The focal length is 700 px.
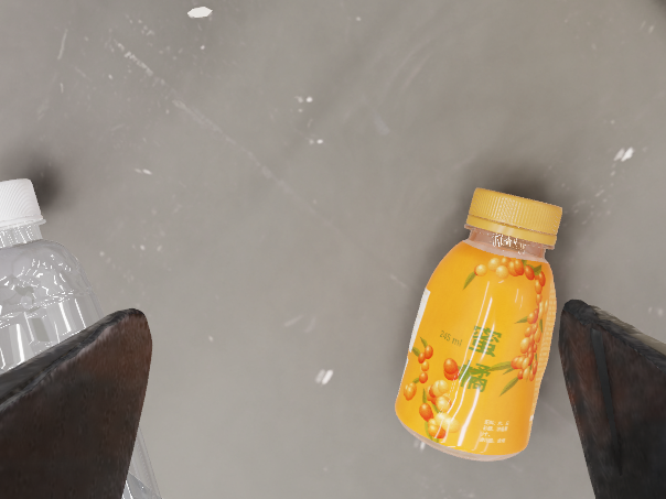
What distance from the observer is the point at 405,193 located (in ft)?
1.151

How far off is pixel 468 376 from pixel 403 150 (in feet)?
0.384

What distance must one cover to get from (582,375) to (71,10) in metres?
0.325

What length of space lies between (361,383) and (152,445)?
124mm

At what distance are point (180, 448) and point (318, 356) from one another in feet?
0.315

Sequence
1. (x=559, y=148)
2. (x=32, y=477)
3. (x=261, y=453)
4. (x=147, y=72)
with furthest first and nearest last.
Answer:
(x=261, y=453), (x=147, y=72), (x=559, y=148), (x=32, y=477)

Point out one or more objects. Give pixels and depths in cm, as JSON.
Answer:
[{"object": "orange plastic bottle", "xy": [451, 399], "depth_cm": 29.9}]

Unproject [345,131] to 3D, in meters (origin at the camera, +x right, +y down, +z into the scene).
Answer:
(0.006, -0.059, 0.350)

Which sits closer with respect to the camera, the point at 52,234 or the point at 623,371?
the point at 623,371

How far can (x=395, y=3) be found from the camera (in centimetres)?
33.7

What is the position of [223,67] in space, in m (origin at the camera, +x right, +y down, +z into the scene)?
(-0.055, -0.091, 0.354)

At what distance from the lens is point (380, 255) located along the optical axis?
35.8cm

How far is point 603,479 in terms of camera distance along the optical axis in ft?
0.409

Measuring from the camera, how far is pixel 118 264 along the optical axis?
37.9 centimetres

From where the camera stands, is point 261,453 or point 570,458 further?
point 261,453

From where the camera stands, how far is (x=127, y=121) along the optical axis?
36.6 cm

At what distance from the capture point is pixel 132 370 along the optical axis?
0.140 metres

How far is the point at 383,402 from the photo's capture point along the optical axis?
37.0 cm
